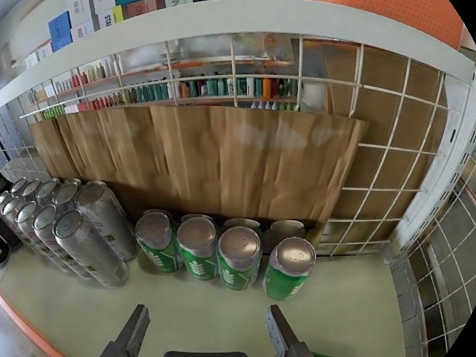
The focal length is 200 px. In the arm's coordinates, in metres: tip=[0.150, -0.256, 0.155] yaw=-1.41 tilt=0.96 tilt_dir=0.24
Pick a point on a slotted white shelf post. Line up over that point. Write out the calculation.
Slotted white shelf post: pixel (440, 183)
Where the gripper would land: (222, 341)
Gap right in the image: about 0.330 m
Gap up in the image: about 0.087 m
Image right, in the arm's axes = (cos(yaw), sin(yaw)) = (cos(-1.41), sin(-1.41)) = (0.160, -0.987)
Image up, in the arm's axes = (-sin(yaw), cos(yaw)) = (0.987, 0.160)
Move = gap right * image right + gap up * image up = 0.330 * (0.160, -0.987) + 0.087 * (0.987, 0.160) = (0.139, -0.312) m
New position = tip + move = (0.150, -0.256) + (0.139, -0.312) = (0.289, -0.568) m
Distance to move = sqrt(0.139^2 + (-0.312)^2) = 0.342 m
Lined up before the move (within 0.02 m)? 0.342 >= 0.02, so no
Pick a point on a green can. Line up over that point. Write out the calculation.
Green can: pixel (285, 264)
Where the gripper would land: (222, 341)
Gap right in the image: about 0.086 m
Gap up in the image: about 0.078 m
Image right, in the arm's axes = (cos(yaw), sin(yaw)) = (cos(-1.41), sin(-1.41)) = (0.160, -0.987)
Image up, in the arm's axes = (-sin(yaw), cos(yaw)) = (0.987, 0.160)
Move = gap right * image right + gap up * image up = 0.086 * (0.160, -0.987) + 0.078 * (0.987, 0.160) = (0.091, -0.072) m
New position = tip + move = (0.150, -0.256) + (0.091, -0.072) = (0.241, -0.328) m
Distance to move = sqrt(0.091^2 + (-0.072)^2) = 0.116 m
Lined up before the move (within 0.02 m)? 0.116 >= 0.02, so no
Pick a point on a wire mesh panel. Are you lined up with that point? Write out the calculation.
Wire mesh panel: pixel (299, 88)
Where the gripper would land: (222, 341)
Gap right in the image: about 0.095 m
Gap up in the image: about 0.153 m
Image right, in the arm's axes = (cos(yaw), sin(yaw)) = (cos(-1.41), sin(-1.41)) = (0.160, -0.987)
Image up, in the arm's axes = (-sin(yaw), cos(yaw)) = (0.987, 0.160)
Move = gap right * image right + gap up * image up = 0.095 * (0.160, -0.987) + 0.153 * (0.987, 0.160) = (0.166, -0.069) m
New position = tip + move = (0.150, -0.256) + (0.166, -0.069) = (0.316, -0.325) m
Distance to move = sqrt(0.166^2 + (-0.069)^2) = 0.180 m
Lined up (within 0.02 m)? 0.180 >= 0.02, so no
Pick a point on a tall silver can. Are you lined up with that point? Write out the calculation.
Tall silver can: pixel (82, 243)
Where the gripper would land: (222, 341)
Gap right in the image: about -0.181 m
Gap up in the image: about 0.096 m
Image right, in the arm's axes = (cos(yaw), sin(yaw)) = (cos(-1.41), sin(-1.41)) = (0.160, -0.987)
Image up, in the arm's axes = (-sin(yaw), cos(yaw)) = (0.987, 0.160)
Move = gap right * image right + gap up * image up = -0.181 * (0.160, -0.987) + 0.096 * (0.987, 0.160) = (0.066, 0.194) m
New position = tip + move = (0.150, -0.256) + (0.066, 0.194) = (0.216, -0.062) m
Distance to move = sqrt(0.066^2 + 0.194^2) = 0.205 m
Lined up (within 0.02 m)? 0.205 >= 0.02, so no
